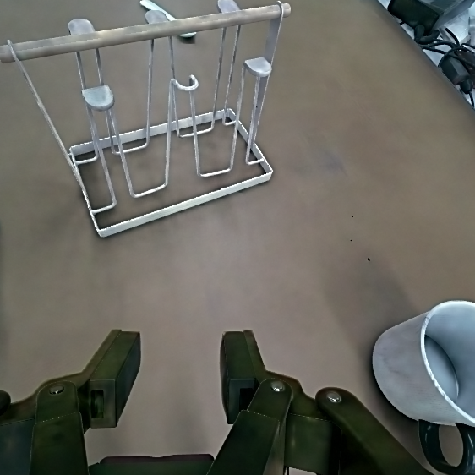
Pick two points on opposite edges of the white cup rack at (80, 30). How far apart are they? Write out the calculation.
True size ≈ 18.3 cm
Edge pixels: (141, 24), (201, 203)
Size in pixels = √((201 - 141)² + (203 - 24)²) = 189 px
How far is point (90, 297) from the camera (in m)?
0.313
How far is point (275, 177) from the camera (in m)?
0.415
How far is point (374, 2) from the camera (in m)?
0.692
